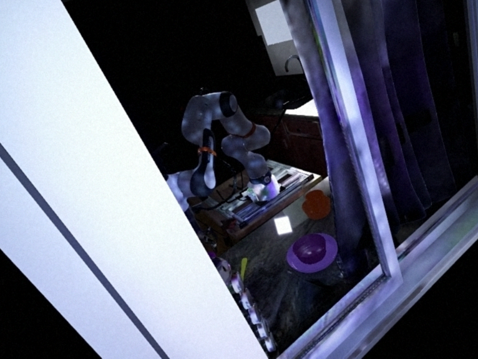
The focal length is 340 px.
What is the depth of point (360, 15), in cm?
78.5
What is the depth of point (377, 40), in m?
0.850
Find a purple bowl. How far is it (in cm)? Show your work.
Location: (304, 251)
Edges: (292, 249), (325, 249)
Size in pixels = 325 − 292 = 33 px
Physical size ≈ 12.0 cm
Depth = focal length × physical size ÷ size in pixels = 340 × 12.0 ÷ 33 = 123.6 cm
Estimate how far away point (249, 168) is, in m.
1.718
